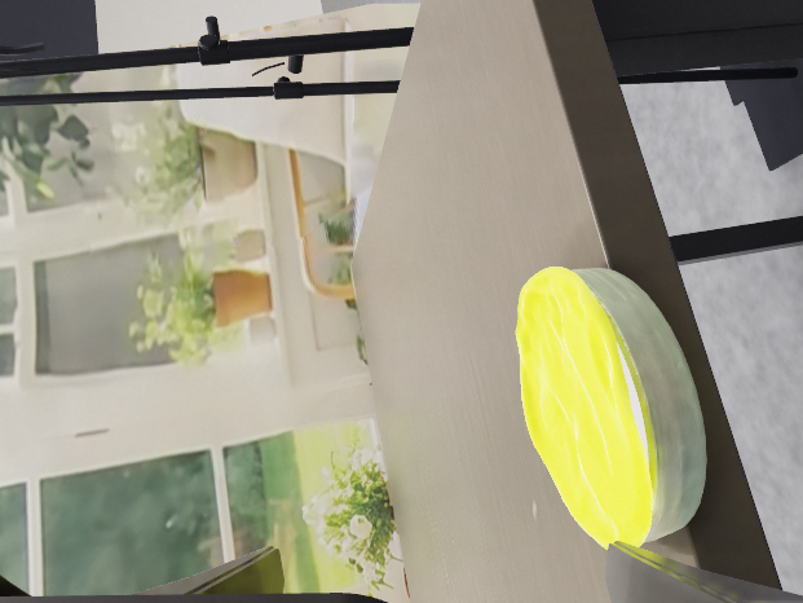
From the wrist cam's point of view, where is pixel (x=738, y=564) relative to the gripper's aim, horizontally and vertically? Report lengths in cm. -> Right 9.1 cm, then down 4.3 cm.
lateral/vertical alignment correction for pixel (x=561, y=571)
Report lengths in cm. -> Right 6.1 cm, then down 14.0 cm.
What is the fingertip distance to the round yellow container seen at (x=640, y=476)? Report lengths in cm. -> 6.5 cm.
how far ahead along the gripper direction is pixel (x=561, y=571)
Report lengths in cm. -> 11.0 cm.
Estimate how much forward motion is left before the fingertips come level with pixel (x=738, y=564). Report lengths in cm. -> 3.6 cm.
